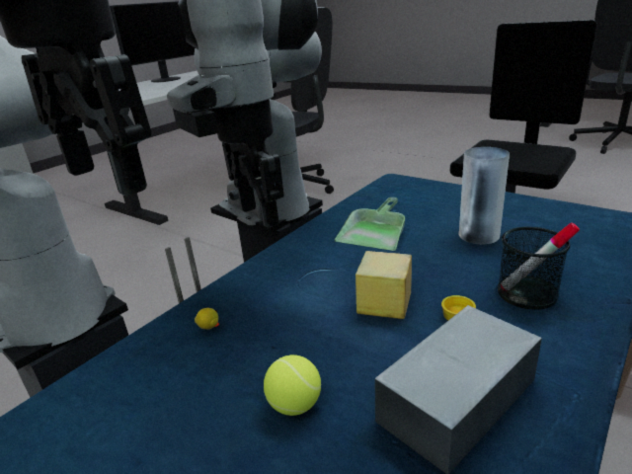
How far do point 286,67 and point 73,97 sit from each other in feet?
2.009

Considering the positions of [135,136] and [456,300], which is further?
[456,300]

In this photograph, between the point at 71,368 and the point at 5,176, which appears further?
the point at 71,368

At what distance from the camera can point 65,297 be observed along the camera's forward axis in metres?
0.680

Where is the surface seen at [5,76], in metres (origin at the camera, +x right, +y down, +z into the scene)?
(-0.382, -0.197, 0.571)

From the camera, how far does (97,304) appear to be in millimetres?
733

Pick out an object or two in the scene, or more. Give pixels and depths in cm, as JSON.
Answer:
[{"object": "yellow-green tennis ball", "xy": [292, 374], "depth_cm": 51.0}, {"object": "yellow cube", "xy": [390, 285], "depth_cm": 66.1}, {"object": "yellow rubber duck", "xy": [205, 319], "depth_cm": 67.6}, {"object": "black pen cup", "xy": [516, 296], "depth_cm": 68.0}, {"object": "light green dustpan", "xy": [377, 226], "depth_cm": 95.9}, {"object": "tall cylinder", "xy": [473, 215], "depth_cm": 84.3}]

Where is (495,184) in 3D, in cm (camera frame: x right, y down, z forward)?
(31.1, -9.2, 80.7)

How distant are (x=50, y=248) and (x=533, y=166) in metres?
1.820

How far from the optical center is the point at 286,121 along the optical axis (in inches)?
37.07

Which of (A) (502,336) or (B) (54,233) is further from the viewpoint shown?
(B) (54,233)

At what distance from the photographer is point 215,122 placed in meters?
0.553

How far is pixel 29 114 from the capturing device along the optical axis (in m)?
0.592

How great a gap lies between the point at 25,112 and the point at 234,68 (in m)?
0.277

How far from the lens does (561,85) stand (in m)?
2.046

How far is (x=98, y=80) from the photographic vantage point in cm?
32.0

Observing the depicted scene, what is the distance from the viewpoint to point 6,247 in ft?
2.035

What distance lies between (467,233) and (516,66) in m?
1.603
